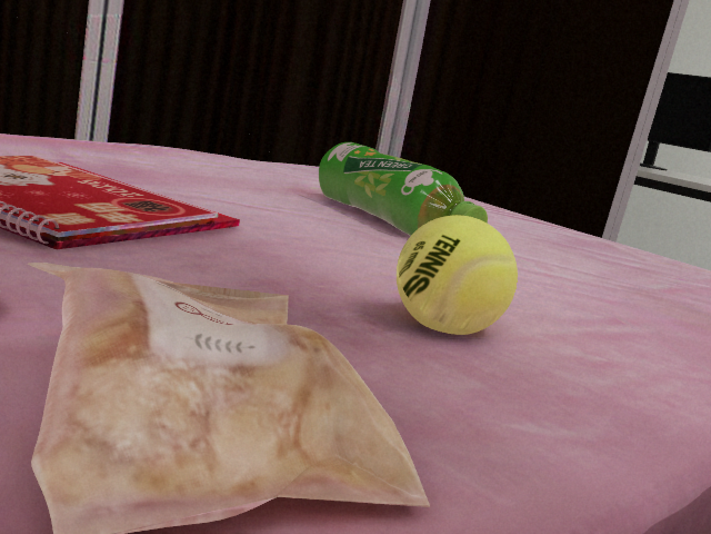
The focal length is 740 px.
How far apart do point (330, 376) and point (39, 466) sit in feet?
0.296

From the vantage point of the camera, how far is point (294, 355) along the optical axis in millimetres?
234

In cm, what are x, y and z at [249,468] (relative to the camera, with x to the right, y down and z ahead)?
(-3.0, 5.8, 21.0)

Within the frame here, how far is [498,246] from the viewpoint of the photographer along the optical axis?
0.394 metres

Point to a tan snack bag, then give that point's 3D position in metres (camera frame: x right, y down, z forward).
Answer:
(149, 445), at (-0.056, 0.048, 0.197)

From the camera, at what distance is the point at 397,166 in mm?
697

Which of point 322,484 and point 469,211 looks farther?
point 469,211

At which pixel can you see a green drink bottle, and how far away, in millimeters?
(410, 191), 660 millimeters

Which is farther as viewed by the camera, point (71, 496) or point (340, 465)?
point (340, 465)

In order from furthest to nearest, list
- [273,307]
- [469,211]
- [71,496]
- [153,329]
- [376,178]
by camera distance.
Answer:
1. [376,178]
2. [469,211]
3. [273,307]
4. [153,329]
5. [71,496]

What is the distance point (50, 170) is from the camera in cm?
58.5

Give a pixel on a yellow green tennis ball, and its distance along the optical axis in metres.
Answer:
[481, 277], 0.385 metres

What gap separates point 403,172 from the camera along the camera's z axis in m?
0.680

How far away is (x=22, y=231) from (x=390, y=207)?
335 mm

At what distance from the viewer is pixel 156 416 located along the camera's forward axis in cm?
20.4

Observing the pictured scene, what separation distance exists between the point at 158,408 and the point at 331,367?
57mm

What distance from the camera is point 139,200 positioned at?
0.537 meters

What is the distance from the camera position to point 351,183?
0.734 m

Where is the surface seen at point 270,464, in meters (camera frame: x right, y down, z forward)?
(-0.025, 0.057, 0.214)

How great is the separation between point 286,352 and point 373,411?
0.111 ft
